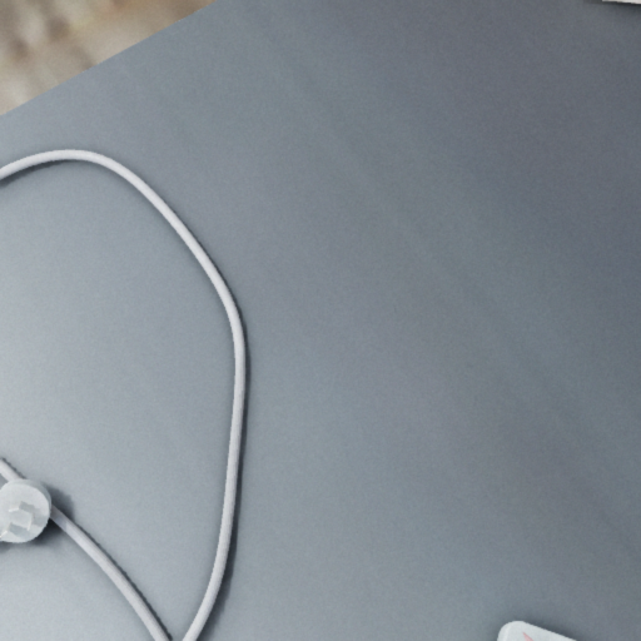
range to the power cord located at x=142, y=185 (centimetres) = 66
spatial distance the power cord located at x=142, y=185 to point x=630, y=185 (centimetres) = 37
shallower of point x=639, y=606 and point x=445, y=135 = point x=639, y=606
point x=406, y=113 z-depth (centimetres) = 68
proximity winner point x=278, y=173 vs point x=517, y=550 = point x=517, y=550
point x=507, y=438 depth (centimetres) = 59
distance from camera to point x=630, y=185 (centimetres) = 65
